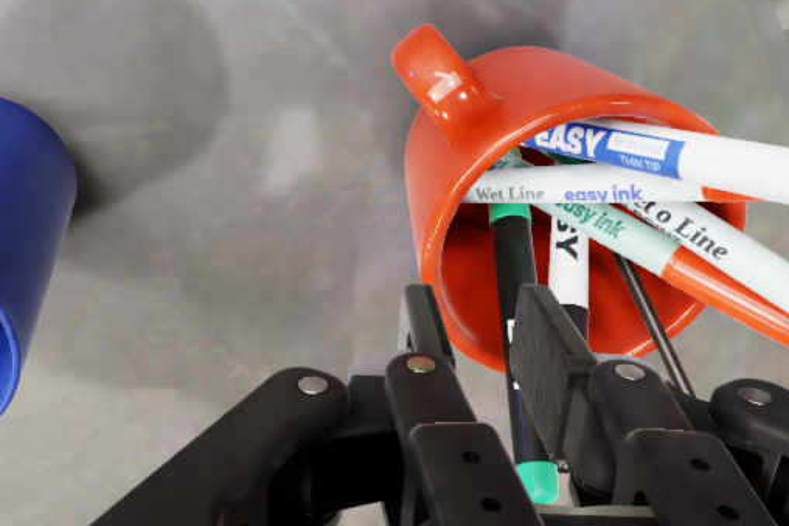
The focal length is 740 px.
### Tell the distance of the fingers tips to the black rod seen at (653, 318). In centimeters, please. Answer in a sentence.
From the fingertips, the distance to the black rod seen at (653, 318) comes to 8.6 cm.

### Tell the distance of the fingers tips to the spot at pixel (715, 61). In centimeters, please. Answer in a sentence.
From the fingertips, the distance to the spot at pixel (715, 61) comes to 16.8 cm.

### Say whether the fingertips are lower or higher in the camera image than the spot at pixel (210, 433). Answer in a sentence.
The fingertips are higher in the camera image.

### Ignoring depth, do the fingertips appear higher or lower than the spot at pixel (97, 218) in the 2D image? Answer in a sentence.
The fingertips are lower in the 2D image.

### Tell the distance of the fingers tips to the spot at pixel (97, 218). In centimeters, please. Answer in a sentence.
From the fingertips, the distance to the spot at pixel (97, 218) comes to 16.7 cm.

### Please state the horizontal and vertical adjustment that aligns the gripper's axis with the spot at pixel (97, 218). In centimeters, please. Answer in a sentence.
The alignment correction needed for the spot at pixel (97, 218) in the gripper's frame is 12.1 cm left and 1.5 cm down.

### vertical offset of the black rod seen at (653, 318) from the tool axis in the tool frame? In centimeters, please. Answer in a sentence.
For the arm to point straight at the black rod seen at (653, 318), its up/down shift in the end effector's frame is 2.4 cm down.

